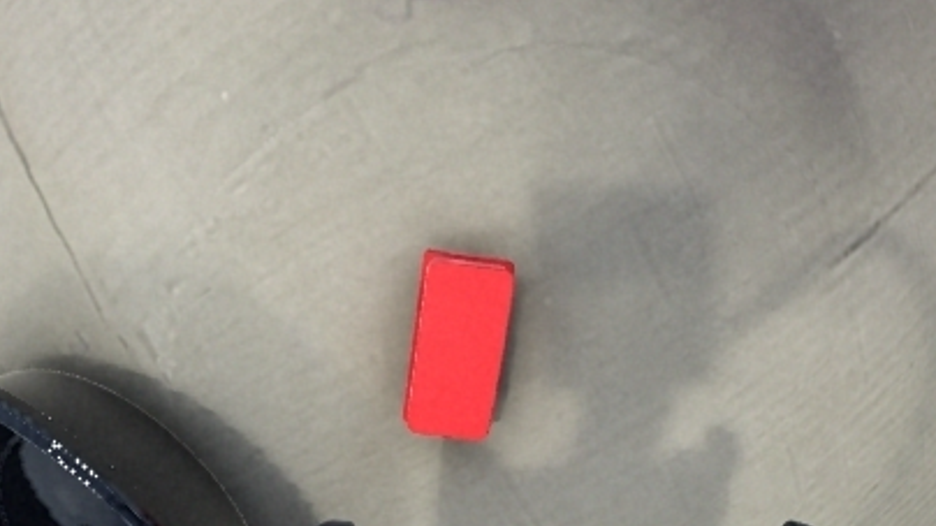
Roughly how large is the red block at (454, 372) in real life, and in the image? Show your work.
Actual size ≈ 3.9 cm
Endpoints: (446, 437), (470, 254)
Apparent size = sqrt((470 - 446)^2 + (437 - 254)^2) = 185 px
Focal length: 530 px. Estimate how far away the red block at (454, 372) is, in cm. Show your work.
Distance = focal length * actual size / apparent size = 530 * 3.9 / 185 = 11.2 cm
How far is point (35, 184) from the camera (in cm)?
11.6
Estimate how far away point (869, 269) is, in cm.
11.4
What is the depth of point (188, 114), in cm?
11.2
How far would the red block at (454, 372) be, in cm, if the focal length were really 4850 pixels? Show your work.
Distance = focal length * actual size / apparent size = 4850 * 3.9 / 185 = 102.2 cm
